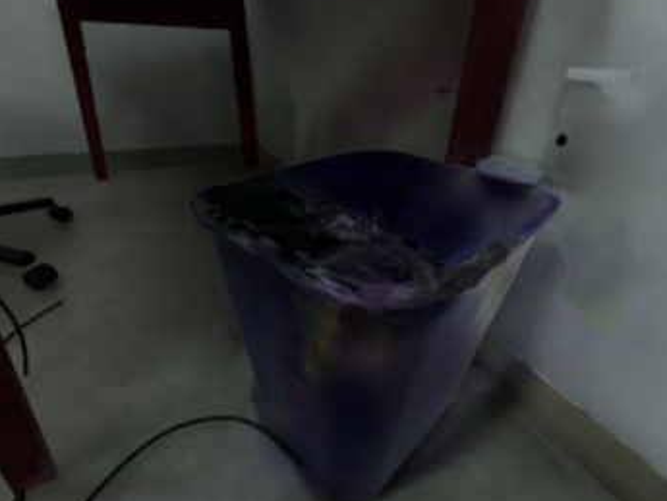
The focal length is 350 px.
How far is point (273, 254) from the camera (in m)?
0.272
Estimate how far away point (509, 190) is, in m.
0.483
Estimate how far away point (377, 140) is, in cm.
88.3
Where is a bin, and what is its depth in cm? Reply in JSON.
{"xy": [366, 327], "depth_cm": 26.0}
